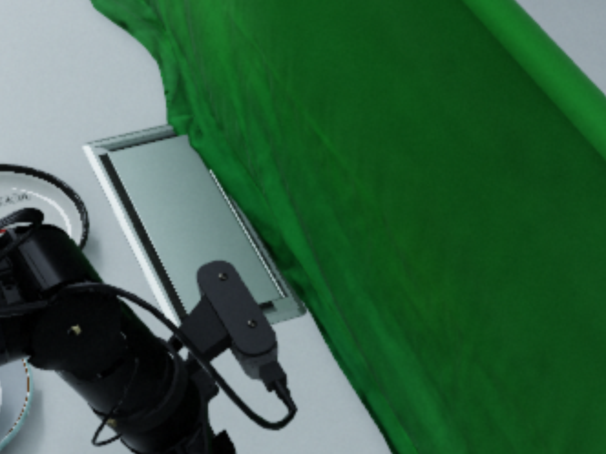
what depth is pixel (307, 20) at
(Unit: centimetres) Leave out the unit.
109.9
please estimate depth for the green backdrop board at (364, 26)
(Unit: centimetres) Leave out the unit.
100.3
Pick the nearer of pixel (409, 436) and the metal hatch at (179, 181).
pixel (409, 436)
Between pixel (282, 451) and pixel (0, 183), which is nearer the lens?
pixel (282, 451)
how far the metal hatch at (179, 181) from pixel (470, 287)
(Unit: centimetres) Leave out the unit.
46.9
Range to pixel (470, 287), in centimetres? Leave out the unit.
92.8
